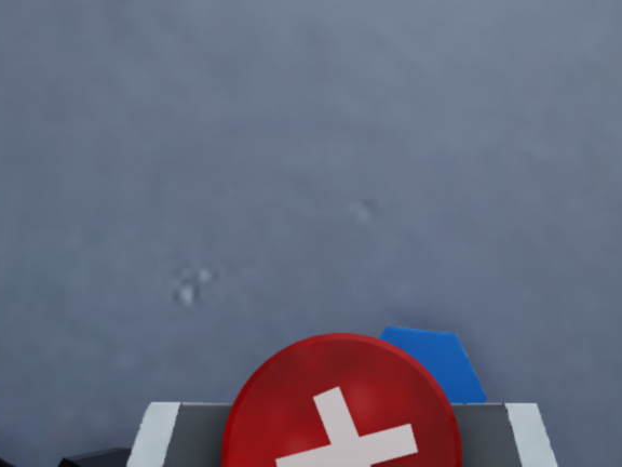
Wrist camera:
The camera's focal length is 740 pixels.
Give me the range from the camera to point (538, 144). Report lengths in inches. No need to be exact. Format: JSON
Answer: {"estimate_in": 8}
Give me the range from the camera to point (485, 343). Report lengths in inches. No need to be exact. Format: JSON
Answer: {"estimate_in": 8}
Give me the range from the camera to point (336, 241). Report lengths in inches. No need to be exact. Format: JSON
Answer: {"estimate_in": 8}
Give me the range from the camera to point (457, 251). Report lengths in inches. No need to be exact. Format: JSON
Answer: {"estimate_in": 8}
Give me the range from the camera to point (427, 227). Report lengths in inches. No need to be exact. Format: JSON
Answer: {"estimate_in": 8}
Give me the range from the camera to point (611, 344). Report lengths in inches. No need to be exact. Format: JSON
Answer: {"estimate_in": 8}
